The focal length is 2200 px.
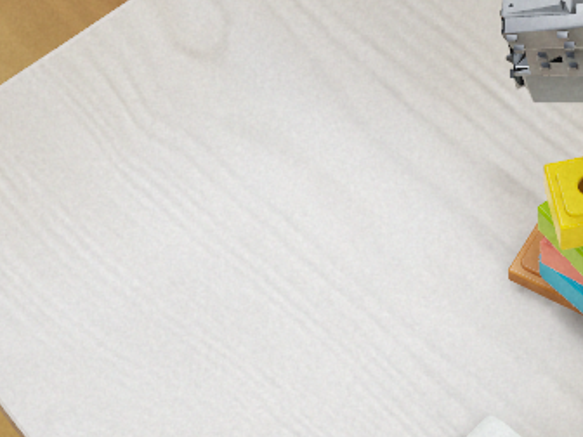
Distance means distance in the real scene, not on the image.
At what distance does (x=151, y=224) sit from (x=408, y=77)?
0.140m

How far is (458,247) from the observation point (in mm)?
993

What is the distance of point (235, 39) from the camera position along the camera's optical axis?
1062 millimetres

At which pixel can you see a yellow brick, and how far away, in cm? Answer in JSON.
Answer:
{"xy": [578, 188], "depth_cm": 90.0}

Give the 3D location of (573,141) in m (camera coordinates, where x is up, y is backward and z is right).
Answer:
(0.036, -1.013, 0.130)

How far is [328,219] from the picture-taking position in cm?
100.8

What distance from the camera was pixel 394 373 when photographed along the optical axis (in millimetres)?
966

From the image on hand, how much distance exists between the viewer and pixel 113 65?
106.3 centimetres

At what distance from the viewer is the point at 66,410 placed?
976 millimetres

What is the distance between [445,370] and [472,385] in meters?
0.014

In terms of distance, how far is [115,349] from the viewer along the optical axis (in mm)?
988

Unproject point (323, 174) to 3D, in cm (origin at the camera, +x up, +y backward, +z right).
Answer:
(2.0, -102.0, 1.5)

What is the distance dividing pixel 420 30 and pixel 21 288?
0.740ft

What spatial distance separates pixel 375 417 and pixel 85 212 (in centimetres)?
17.2

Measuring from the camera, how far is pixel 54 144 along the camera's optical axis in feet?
3.426
